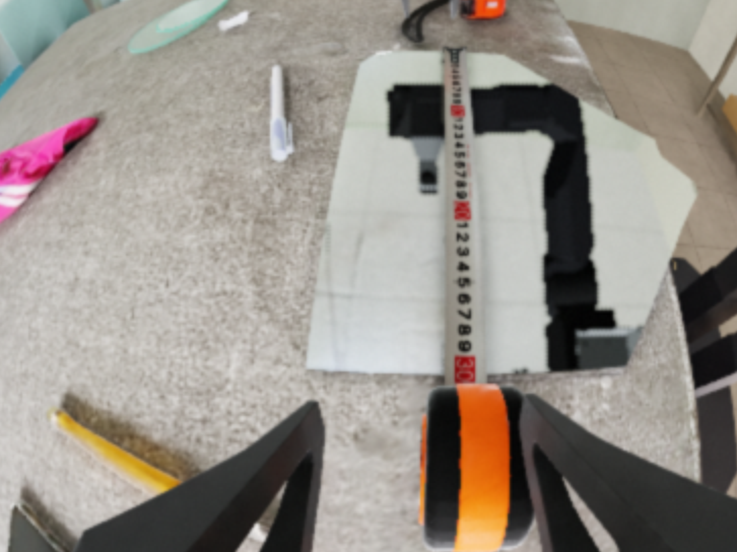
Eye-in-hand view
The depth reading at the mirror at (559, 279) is 20 centimeters.
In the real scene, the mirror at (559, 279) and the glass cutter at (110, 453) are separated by 28 centimeters, point to point.
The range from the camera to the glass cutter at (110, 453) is 17 centimeters.
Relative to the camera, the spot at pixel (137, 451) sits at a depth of 18 centimeters.
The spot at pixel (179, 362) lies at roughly 21 centimeters from the camera.
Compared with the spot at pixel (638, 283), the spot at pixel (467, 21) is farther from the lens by 17 centimeters.
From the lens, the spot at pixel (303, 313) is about 21 centimeters away.
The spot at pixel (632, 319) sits 18 centimeters from the camera.
